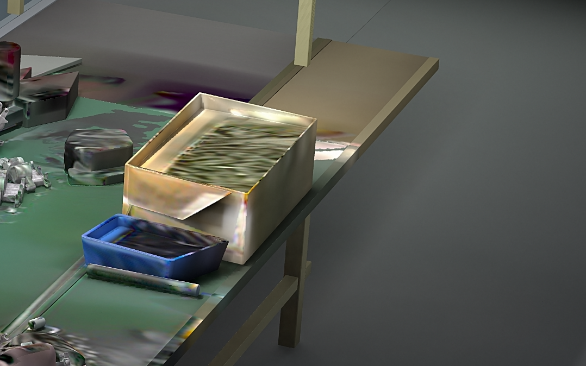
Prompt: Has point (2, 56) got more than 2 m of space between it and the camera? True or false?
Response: true

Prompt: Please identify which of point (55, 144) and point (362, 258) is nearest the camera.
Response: Point (55, 144) is nearer the lens.

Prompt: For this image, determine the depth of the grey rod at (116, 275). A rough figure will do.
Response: I'd say 4.3 m.

